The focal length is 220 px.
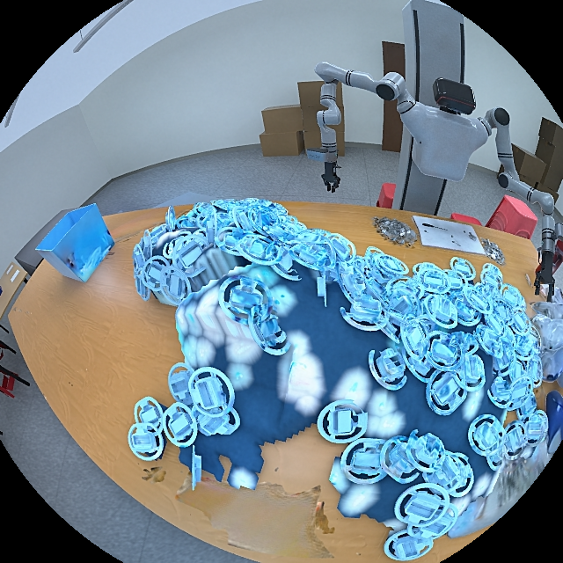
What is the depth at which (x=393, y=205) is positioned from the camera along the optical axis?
3.548 ft

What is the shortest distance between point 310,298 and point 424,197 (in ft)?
2.88

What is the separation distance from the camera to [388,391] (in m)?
0.37

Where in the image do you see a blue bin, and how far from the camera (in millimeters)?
(78, 251), 778 millimeters

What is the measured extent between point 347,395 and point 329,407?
4.2 centimetres

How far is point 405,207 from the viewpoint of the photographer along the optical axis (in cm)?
95.3

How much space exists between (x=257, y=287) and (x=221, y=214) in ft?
1.40

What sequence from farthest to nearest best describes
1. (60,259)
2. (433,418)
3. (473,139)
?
(60,259) > (473,139) > (433,418)

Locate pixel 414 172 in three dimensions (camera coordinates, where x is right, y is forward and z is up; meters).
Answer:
(0.605, 0.800, 0.493)

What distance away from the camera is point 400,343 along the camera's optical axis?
43.1cm

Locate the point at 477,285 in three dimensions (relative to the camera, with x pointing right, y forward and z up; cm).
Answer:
(57.7, 47.7, -1.2)

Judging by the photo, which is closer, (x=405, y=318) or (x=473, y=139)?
(x=405, y=318)

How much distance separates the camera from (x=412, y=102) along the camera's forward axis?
48.4 centimetres

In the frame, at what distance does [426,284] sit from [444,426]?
0.37 metres

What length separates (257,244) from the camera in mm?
470

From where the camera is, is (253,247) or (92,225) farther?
(92,225)

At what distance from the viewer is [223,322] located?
1.414 ft

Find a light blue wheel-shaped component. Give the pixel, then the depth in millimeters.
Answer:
(397,269), 569 millimeters

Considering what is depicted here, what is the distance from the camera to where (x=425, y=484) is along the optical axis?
0.710ft
